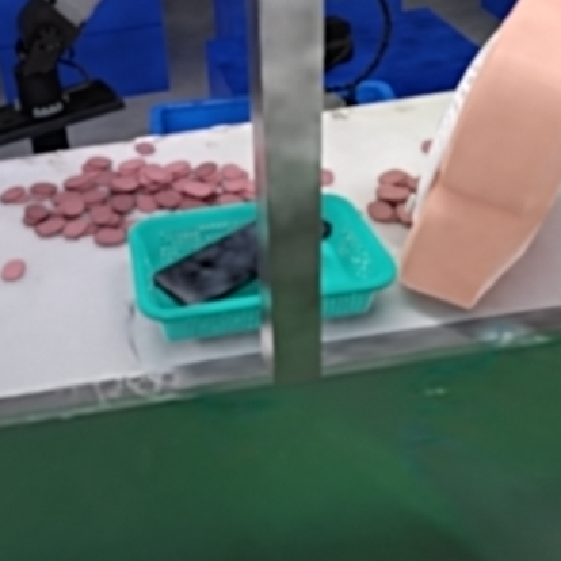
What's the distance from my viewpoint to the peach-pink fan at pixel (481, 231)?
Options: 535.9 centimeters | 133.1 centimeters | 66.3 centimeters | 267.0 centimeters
66.3 centimeters
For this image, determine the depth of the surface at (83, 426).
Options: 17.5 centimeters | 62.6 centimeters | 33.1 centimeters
62.6 centimeters
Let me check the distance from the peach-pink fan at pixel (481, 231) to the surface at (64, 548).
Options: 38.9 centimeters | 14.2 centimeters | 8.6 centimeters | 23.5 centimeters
38.9 centimeters
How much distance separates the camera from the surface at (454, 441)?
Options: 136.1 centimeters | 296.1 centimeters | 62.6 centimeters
62.6 centimeters
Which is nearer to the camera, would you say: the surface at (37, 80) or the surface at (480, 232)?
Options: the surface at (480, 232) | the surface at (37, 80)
the surface at (480, 232)
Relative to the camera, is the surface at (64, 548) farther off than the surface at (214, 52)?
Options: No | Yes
No
